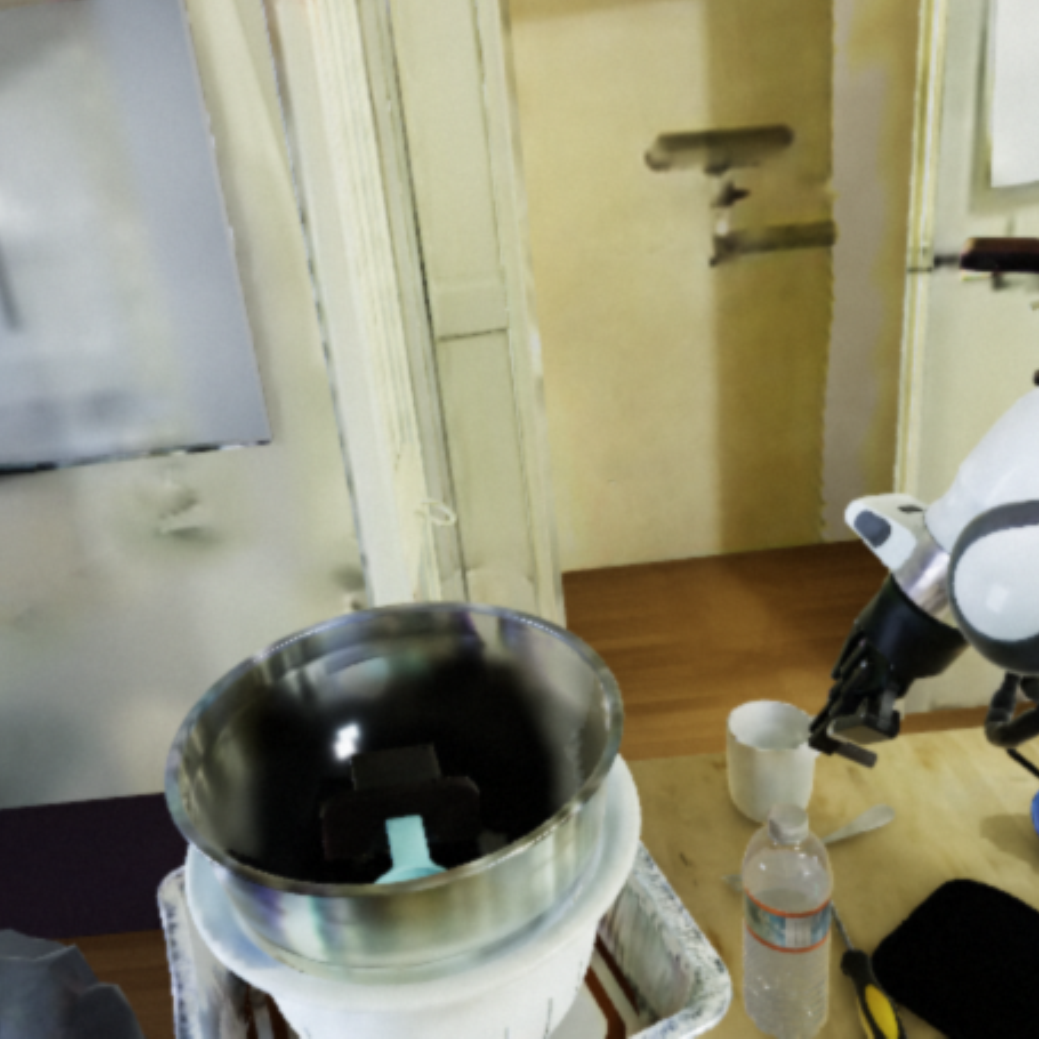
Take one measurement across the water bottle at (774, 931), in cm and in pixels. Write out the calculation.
Physical span ≈ 6.4 cm
Edge pixels: (742, 931), (831, 931)
Apparent span = 831 − 742 = 89 px
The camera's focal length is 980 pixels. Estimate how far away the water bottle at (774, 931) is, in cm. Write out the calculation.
Distance = focal length × physical span ÷ apparent span = 980 × 6.4 ÷ 89 = 70.5 cm
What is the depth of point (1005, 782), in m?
0.986
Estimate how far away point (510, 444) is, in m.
2.221
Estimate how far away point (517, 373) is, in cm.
214.6
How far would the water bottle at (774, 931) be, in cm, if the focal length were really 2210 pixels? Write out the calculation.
Distance = focal length × physical span ÷ apparent span = 2210 × 6.4 ÷ 89 = 158.9 cm
